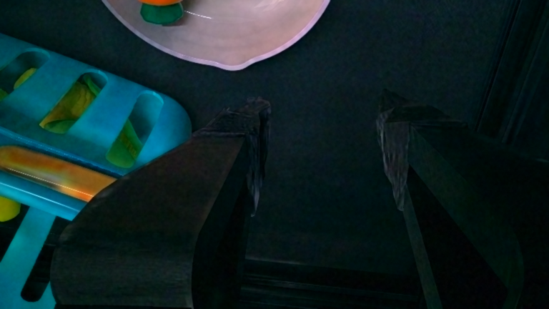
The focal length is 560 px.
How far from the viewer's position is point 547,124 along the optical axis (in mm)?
286

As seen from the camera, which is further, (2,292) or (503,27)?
(2,292)

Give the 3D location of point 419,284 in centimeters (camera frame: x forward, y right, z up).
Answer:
(42.8, 11.1, -9.9)

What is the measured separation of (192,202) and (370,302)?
36.3 cm

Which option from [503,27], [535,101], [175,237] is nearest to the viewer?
[175,237]

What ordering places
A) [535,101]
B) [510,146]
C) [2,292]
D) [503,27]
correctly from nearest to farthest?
[510,146]
[503,27]
[535,101]
[2,292]

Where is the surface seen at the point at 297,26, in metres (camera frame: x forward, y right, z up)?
(0.266, 0.011, 0.061)

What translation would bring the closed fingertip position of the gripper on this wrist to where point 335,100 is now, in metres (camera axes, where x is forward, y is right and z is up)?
(0.175, 0.023, 0.017)

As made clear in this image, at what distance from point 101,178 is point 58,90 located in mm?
87

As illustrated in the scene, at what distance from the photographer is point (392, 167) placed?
0.429ft

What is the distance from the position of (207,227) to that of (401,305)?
1.215 feet

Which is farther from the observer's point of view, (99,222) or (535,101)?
(535,101)

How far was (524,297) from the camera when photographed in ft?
0.244

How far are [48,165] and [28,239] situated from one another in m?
0.179

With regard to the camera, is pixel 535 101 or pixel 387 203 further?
pixel 387 203

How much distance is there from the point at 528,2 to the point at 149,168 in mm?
216

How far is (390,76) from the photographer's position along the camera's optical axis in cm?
30.9

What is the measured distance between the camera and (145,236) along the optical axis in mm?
78

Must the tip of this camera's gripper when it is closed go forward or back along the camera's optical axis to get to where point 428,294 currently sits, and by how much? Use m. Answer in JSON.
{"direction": "back", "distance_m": 0.032}

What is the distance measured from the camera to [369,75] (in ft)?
1.017

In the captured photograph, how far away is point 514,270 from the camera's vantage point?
0.075 metres

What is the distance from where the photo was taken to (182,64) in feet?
1.047

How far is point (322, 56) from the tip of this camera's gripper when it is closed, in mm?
162

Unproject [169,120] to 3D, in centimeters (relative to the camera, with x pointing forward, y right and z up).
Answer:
(30.6, -5.7, 1.8)

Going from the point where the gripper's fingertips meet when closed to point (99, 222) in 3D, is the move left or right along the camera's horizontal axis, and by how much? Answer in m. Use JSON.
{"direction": "left", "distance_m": 0.038}

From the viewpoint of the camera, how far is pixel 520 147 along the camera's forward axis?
32.4 cm

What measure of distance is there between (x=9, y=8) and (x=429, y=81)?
0.766 feet
